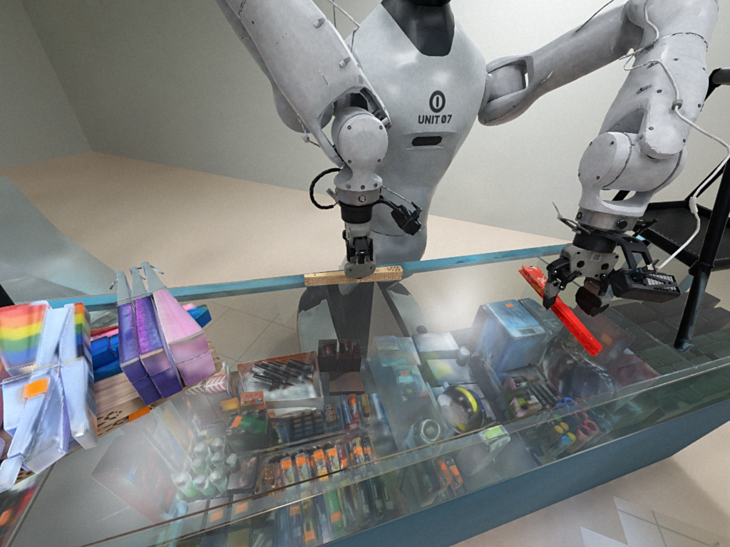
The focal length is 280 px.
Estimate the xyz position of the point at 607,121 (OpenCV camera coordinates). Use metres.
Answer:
(0.388, -0.244, 0.448)

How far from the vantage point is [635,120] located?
414mm

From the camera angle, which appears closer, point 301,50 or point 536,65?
point 301,50

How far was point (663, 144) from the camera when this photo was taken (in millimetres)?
361

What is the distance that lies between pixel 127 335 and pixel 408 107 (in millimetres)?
567

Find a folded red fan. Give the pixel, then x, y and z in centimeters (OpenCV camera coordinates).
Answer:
(585,340), at (37.1, 11.2, 46.9)

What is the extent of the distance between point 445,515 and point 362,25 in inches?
40.78

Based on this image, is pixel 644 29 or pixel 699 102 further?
pixel 644 29

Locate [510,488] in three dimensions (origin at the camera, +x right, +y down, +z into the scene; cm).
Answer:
(33.3, 49.2, 63.8)

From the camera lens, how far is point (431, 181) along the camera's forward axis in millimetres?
715

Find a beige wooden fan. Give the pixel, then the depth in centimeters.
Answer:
[380,275], 58.2 centimeters

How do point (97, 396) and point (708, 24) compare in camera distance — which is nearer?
point (97, 396)

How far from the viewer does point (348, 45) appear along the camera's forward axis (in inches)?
21.56

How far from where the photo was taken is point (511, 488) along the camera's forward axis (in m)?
0.635

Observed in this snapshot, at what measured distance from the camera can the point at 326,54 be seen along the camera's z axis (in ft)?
1.139

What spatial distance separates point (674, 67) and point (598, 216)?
21.2cm

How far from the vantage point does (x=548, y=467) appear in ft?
2.011

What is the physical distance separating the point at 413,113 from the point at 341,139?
0.784 ft

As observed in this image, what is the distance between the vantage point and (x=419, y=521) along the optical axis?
0.574 metres
